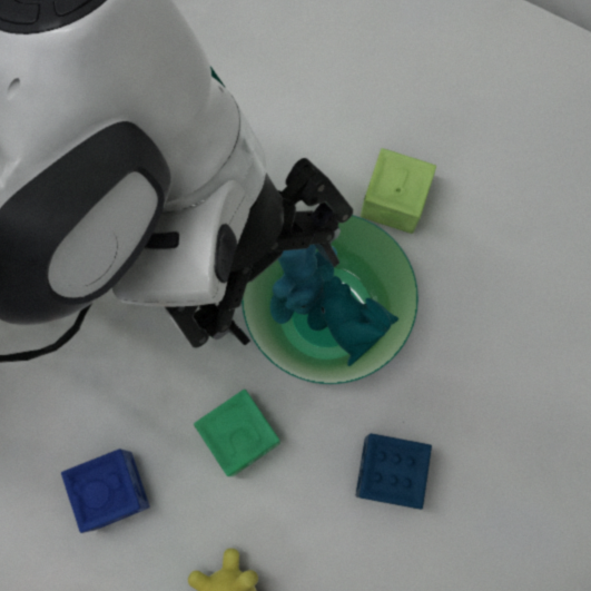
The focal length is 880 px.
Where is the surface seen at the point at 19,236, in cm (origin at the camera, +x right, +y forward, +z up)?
(-12.1, 38.0, 2.6)

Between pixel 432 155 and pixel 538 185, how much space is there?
4.23 inches

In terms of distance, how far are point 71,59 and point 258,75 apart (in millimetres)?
530

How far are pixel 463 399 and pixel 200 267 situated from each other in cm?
41.5

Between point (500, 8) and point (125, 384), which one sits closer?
point (125, 384)

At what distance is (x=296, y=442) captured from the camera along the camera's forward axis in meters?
0.810

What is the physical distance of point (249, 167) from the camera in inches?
19.57

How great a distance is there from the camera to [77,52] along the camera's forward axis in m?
0.373

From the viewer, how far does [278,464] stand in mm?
806

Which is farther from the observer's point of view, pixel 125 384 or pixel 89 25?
pixel 125 384

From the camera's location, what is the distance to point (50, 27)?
1.206 ft

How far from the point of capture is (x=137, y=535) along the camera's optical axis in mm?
793

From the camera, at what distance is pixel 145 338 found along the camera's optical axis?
829 millimetres

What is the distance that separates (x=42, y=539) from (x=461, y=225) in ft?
1.589

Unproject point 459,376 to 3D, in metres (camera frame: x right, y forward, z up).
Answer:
(0.152, 0.822, -0.075)

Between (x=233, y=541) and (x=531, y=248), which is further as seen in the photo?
(x=531, y=248)

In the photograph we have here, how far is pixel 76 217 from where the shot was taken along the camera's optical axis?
0.386 metres
